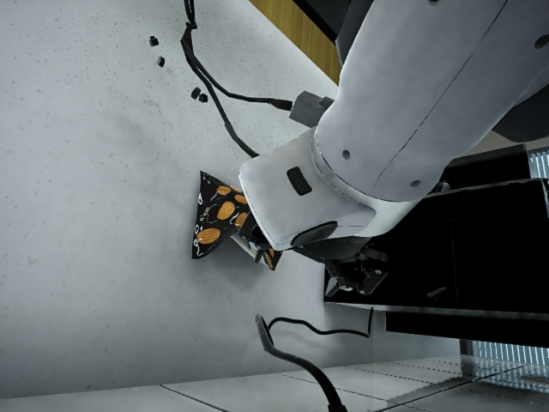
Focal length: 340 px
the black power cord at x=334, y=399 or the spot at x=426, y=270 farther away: spot at x=426, y=270
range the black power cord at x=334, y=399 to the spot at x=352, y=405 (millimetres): 237
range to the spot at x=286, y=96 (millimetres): 669
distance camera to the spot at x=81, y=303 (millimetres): 351
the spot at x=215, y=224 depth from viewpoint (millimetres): 456
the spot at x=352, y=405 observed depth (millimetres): 382
